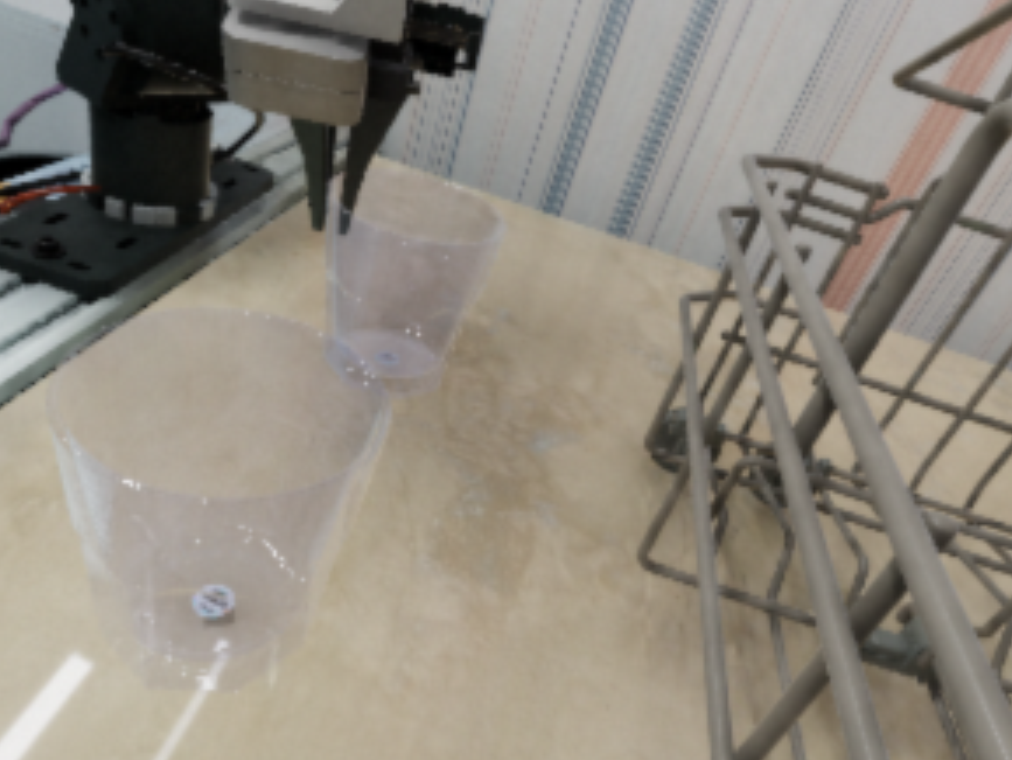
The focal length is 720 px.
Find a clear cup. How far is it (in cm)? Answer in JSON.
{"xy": [253, 450], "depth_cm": 24.0}
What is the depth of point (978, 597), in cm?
35.6
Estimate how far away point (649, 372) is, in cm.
45.1
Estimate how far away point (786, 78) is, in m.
0.630
